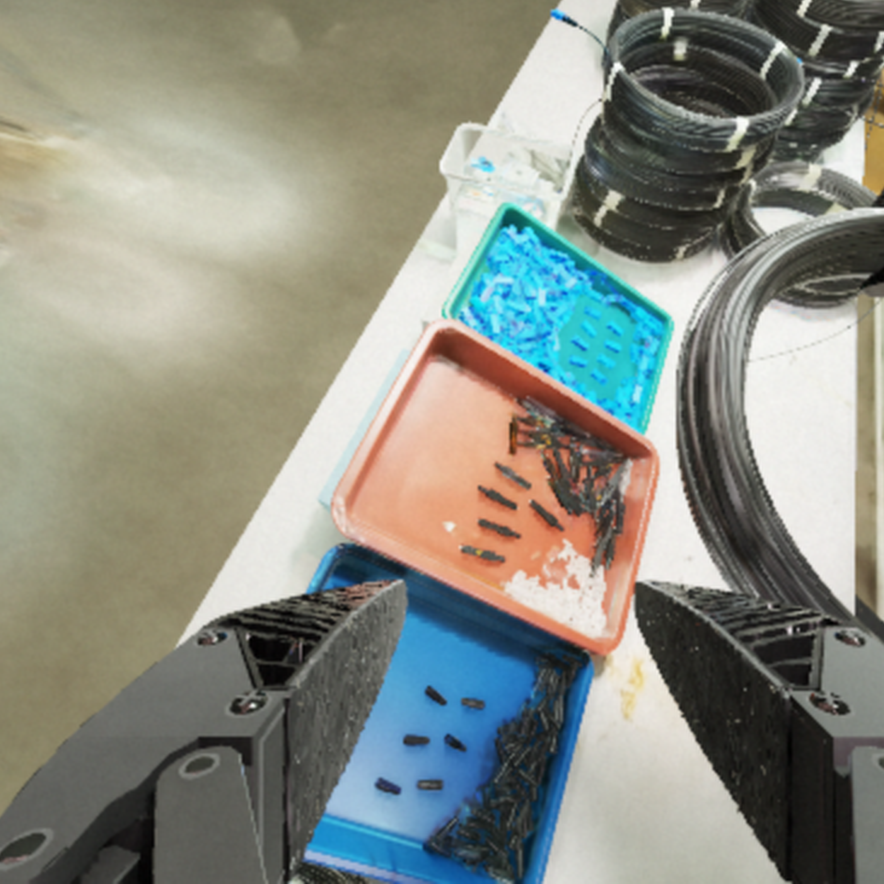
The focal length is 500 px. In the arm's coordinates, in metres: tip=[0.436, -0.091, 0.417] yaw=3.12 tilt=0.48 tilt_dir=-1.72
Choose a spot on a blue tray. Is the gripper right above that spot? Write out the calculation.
Blue tray: at (380, 844)
Where the gripper would land: (479, 640)
Offset right in the image ≈ -0.083 m
Offset up in the image ≈ -0.160 m
Image right, in the arm's axes = (cos(yaw), sin(yaw)) = (cos(3.12), sin(3.12)) = (-1.000, 0.022)
Image up, in the arm's axes = (-sin(yaw), cos(yaw)) = (-0.022, -1.000)
Move = offset right * image right + offset up * image up = -0.083 * (-1.000, 0.022) + (-0.160) * (-0.022, -1.000) = (0.087, 0.158) m
Goal = tip + move = (0.436, -0.091) + (0.087, 0.158) = (0.523, 0.067) m
Length of the move = sqrt(0.087^2 + 0.158^2) = 0.180 m
Lined up (within 0.02 m)? 0.180 >= 0.02, so no
